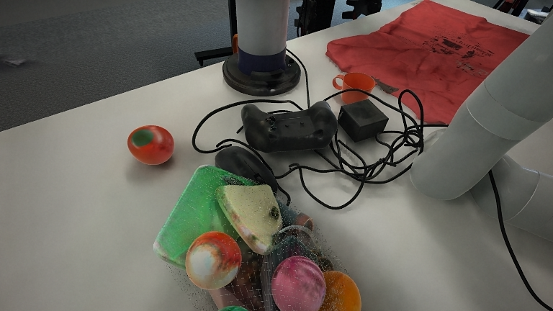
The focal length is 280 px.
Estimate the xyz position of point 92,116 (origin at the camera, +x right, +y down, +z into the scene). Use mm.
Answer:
(-312, -65, 467)

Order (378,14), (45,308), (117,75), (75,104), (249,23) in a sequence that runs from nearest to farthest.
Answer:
(45,308)
(249,23)
(378,14)
(75,104)
(117,75)

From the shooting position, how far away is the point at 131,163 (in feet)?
1.33

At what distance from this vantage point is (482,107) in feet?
0.94

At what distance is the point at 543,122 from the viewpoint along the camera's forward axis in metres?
0.27

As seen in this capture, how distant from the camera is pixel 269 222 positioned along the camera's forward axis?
27.5 cm

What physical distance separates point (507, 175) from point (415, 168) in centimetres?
10.1

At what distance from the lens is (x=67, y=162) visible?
402 mm

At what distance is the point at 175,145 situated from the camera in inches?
16.96

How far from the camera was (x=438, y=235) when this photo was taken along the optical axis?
0.35 meters

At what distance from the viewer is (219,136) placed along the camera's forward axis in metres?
0.45

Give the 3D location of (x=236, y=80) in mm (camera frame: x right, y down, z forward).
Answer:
(-76, -143, 522)

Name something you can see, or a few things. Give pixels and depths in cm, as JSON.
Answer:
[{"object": "black game controller", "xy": [281, 133], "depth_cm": 39.2}, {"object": "black cable", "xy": [392, 107], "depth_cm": 39.7}, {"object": "black power adapter", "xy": [360, 129], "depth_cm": 42.4}, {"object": "red toy tomato", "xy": [154, 138], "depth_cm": 37.9}, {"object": "orange-red cup", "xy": [347, 79], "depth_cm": 51.7}]

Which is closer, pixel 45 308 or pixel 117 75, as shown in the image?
pixel 45 308

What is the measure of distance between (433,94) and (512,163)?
235mm

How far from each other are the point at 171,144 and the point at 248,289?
230 millimetres

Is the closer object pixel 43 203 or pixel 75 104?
pixel 43 203

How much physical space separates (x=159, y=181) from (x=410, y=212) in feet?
1.13
